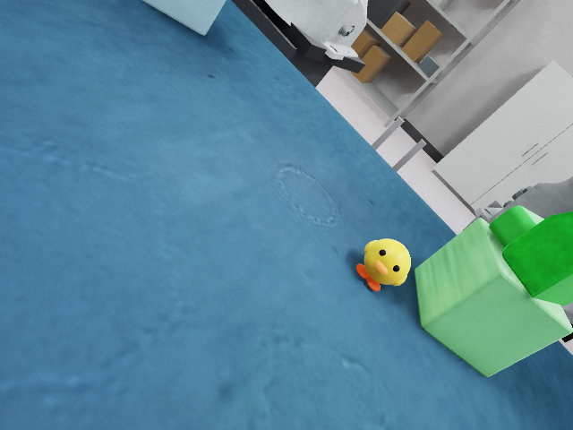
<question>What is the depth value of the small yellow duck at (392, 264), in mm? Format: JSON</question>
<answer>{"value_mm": 282}</answer>
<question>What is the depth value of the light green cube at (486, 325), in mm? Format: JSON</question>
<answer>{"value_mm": 287}</answer>
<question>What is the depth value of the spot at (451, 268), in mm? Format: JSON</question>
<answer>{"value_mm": 312}</answer>
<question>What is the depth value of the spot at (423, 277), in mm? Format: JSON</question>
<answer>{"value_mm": 337}</answer>
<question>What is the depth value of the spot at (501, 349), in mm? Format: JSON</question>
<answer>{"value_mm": 295}</answer>
